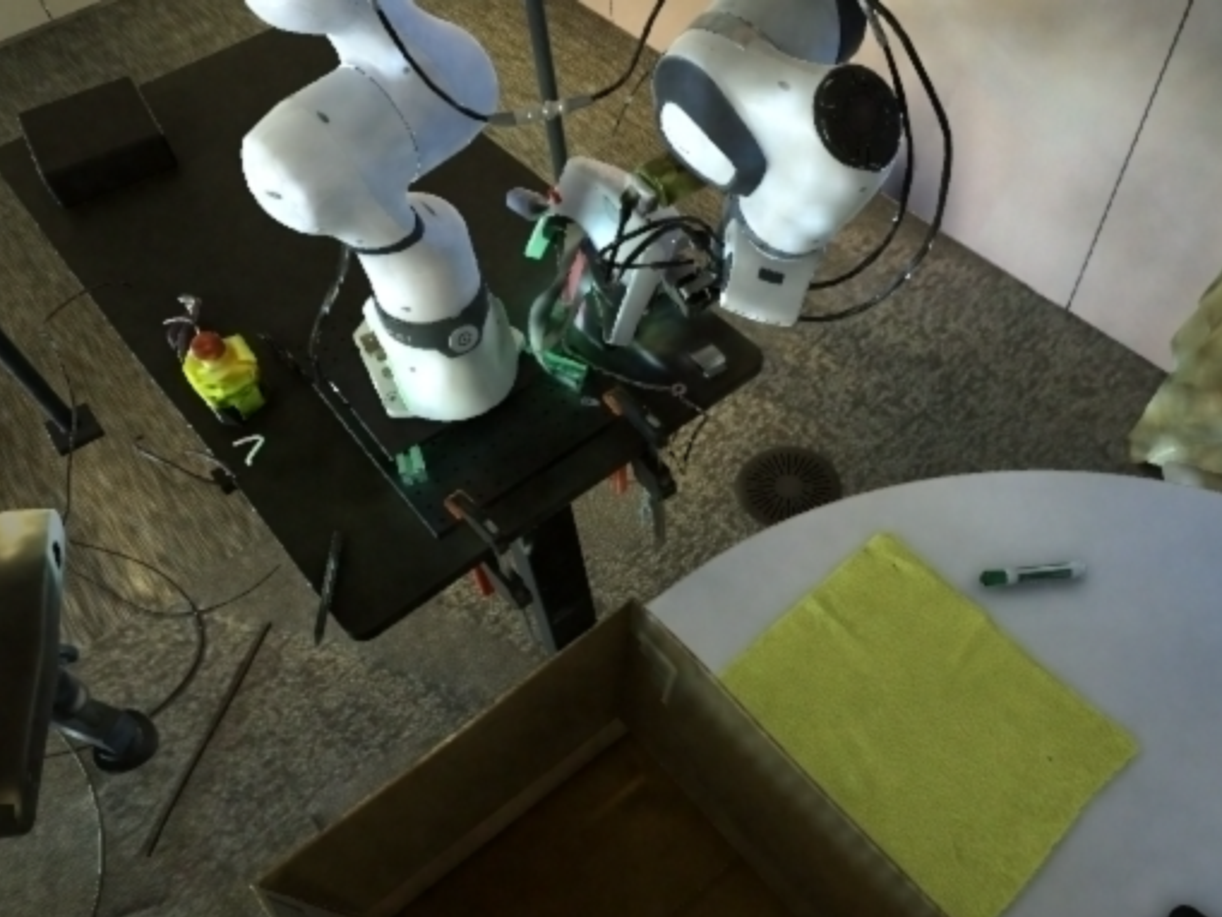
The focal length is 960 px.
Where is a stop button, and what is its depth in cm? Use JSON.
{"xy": [214, 361], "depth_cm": 113.2}
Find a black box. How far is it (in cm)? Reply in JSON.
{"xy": [111, 116], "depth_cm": 146.6}
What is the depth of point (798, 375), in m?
2.28
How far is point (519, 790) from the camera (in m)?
0.92
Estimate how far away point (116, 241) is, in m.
1.39
